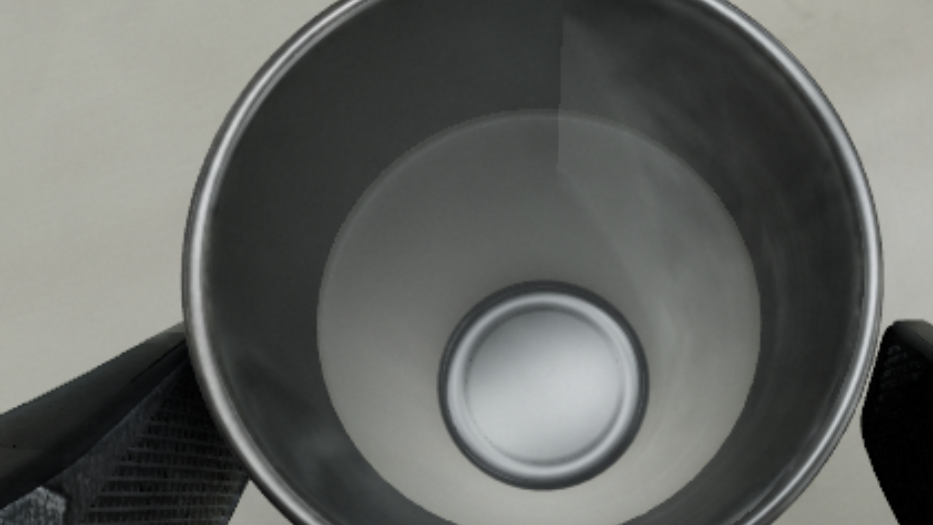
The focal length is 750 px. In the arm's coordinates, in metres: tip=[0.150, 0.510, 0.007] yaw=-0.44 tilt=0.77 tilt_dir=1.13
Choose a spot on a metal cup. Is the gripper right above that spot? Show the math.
Metal cup: at (619, 191)
Where the gripper would land: (569, 373)
Offset right in the picture ≈ 0.009 m
Offset up in the picture ≈ 0.033 m
Picture right, in the arm's axes = (cos(yaw), sin(yaw)) = (cos(-0.44), sin(-0.44)) = (0.905, -0.426)
Picture up, in the arm's axes = (-sin(yaw), cos(yaw)) = (0.426, 0.905)
Move = offset right · picture right + offset up · picture up = 0.009 · (0.905, -0.426) + 0.033 · (0.426, 0.905) = (0.022, 0.026) m
Goal = tip + move = (0.150, 0.510) + (0.022, 0.026) = (0.172, 0.536) m
Distance to move = √(0.022² + 0.026²) = 0.034 m
Lined up (within 0.02 m)? 0.034 ≥ 0.02, so no
